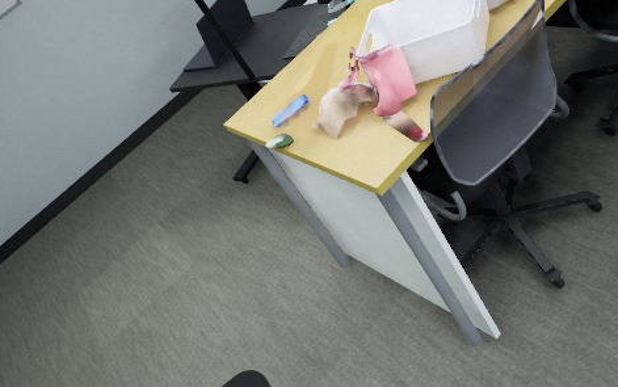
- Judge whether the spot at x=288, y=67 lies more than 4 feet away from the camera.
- yep
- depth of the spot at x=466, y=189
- Estimated at 7.0 feet.
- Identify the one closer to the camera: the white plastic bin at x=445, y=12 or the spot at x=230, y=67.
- the white plastic bin at x=445, y=12
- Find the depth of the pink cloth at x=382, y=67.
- It's roughly 6.5 feet from the lens.
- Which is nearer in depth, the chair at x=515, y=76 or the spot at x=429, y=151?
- The chair at x=515, y=76 is nearer.
